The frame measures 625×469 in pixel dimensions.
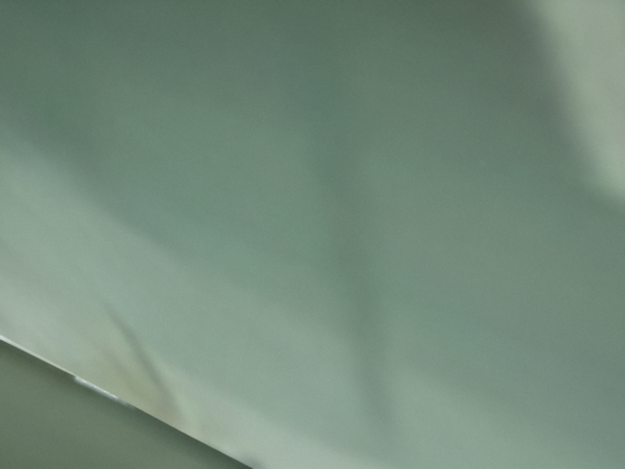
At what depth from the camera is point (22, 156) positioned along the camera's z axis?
0.30 m

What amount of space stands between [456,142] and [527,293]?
25 mm

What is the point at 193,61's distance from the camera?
25.7cm

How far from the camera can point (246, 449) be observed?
0.29 m

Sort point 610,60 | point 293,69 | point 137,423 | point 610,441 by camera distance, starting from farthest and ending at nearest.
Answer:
1. point 137,423
2. point 293,69
3. point 610,441
4. point 610,60

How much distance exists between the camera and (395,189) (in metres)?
0.23

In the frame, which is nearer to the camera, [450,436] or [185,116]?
[450,436]

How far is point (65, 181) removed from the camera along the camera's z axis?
29.6 cm

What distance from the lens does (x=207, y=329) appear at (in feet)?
0.91

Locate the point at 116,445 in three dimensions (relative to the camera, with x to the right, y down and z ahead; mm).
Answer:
(-40, 43, 303)

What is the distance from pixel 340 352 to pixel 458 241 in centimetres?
3.7

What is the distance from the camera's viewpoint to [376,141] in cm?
23.3

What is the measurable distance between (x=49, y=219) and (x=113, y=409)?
0.148 ft

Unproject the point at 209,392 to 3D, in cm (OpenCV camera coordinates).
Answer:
(-2.0, 3.0, 28.6)

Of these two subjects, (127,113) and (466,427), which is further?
(127,113)

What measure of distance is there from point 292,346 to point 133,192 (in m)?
0.04

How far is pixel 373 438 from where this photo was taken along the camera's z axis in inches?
10.08

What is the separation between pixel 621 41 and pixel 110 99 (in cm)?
11.2

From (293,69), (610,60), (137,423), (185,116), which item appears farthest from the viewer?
(137,423)

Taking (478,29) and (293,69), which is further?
(293,69)

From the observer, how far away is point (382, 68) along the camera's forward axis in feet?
0.74

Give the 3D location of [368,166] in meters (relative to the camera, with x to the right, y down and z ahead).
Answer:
(0.009, -0.011, 0.236)

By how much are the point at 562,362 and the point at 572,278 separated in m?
0.01
